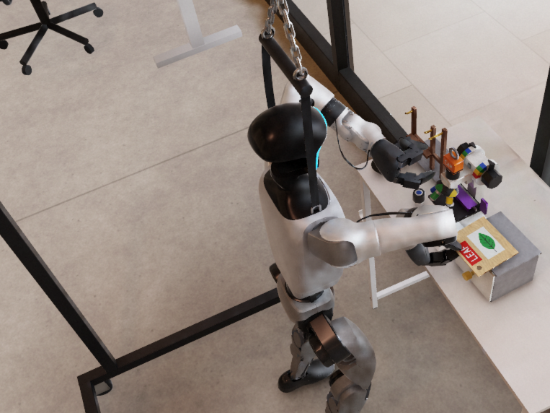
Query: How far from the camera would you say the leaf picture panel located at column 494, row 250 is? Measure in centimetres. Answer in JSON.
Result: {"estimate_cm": 143}
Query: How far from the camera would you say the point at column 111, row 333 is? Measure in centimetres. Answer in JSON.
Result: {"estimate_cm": 249}
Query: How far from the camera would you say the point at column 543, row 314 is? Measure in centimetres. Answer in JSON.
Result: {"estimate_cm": 146}
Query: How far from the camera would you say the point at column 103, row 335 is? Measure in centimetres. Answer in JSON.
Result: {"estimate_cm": 249}
